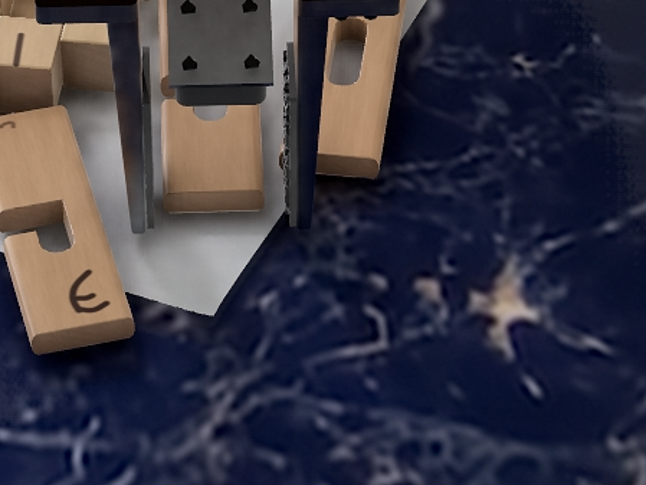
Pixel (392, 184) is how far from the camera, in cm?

Approximately 106.7 cm.

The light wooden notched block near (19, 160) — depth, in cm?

Approximately 105.6 cm.

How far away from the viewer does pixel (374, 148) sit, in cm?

Approximately 106.1 cm.

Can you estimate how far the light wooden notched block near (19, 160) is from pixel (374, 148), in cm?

Approximately 10.3 cm.

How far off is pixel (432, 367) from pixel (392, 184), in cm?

Approximately 7.4 cm.

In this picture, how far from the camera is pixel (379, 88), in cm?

Approximately 107.9 cm.

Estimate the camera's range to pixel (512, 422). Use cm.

Approximately 99.9 cm.

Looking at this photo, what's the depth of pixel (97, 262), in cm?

Approximately 102.6 cm.

